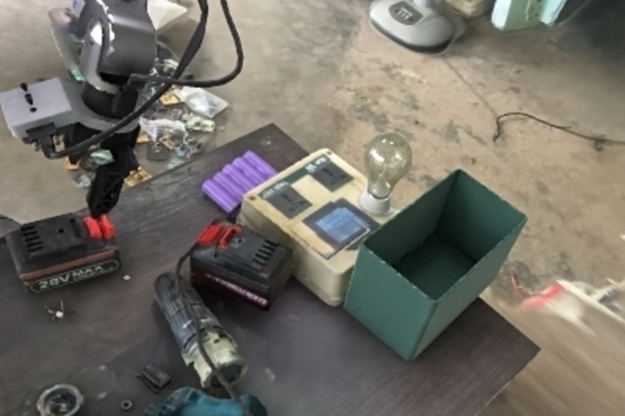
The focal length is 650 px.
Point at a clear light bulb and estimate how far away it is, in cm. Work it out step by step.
Position in the image: (381, 152)
Edges: (364, 166), (410, 166)
Apparent size = 410 - 364 = 46 px
True size ≈ 5.5 cm
Distance = focal length · true size / apparent size = 650 · 5.5 / 46 = 77.7 cm
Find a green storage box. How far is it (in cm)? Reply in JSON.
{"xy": [412, 286], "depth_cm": 70.0}
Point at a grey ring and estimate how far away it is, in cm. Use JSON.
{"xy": [57, 401], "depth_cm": 67.1}
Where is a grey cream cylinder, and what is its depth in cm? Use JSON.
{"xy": [168, 307], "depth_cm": 72.4}
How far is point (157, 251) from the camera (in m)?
0.810
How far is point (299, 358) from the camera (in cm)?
76.1
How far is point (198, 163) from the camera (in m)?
0.912
